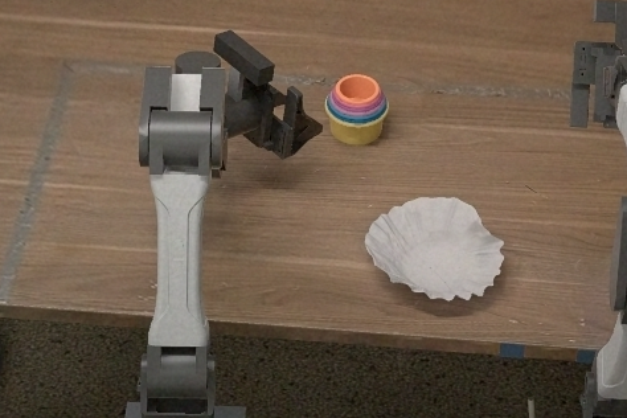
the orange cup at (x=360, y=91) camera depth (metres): 2.8
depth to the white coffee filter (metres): 2.6
